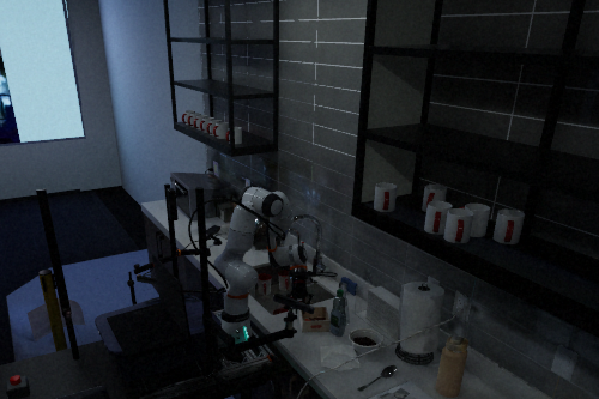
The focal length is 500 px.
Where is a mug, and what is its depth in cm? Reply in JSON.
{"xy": [453, 234], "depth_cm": 164.8}
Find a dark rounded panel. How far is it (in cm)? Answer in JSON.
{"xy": [110, 339], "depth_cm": 199.4}
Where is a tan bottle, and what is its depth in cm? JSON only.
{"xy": [453, 373], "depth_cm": 188.2}
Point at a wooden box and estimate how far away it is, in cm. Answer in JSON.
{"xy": [308, 325], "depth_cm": 233.7}
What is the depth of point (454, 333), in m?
2.131
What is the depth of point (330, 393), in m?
1.967
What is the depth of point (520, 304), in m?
1.815
